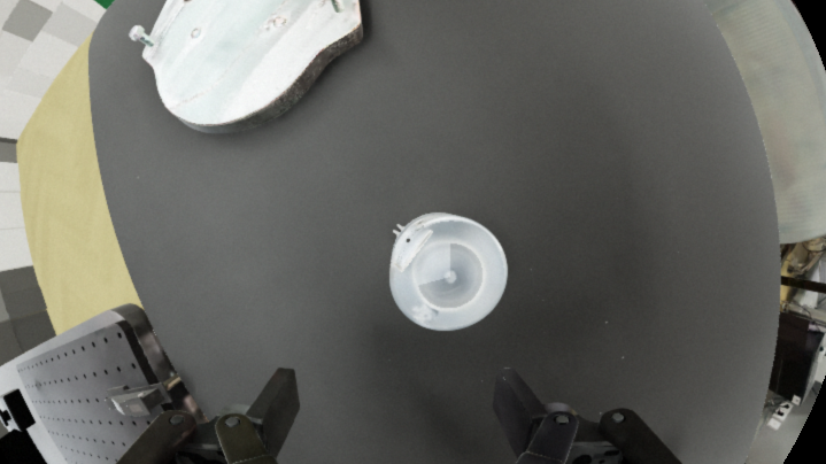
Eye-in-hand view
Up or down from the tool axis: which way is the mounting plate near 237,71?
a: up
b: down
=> a: up
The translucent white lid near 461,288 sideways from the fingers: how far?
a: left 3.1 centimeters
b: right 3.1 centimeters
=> b: right 3.1 centimeters
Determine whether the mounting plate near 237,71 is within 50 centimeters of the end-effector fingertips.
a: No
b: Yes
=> b: Yes
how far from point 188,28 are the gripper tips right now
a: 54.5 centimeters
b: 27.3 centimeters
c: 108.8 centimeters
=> b: 27.3 centimeters
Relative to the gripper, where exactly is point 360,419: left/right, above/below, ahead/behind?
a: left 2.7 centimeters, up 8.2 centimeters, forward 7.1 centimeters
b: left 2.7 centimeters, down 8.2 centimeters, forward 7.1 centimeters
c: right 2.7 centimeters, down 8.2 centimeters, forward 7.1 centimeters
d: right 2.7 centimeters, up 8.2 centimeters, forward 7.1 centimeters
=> b: left 2.7 centimeters, down 8.2 centimeters, forward 7.1 centimeters
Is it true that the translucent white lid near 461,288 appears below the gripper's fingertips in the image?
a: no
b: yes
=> a: no
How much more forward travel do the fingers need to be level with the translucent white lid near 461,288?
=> 1.9 centimeters
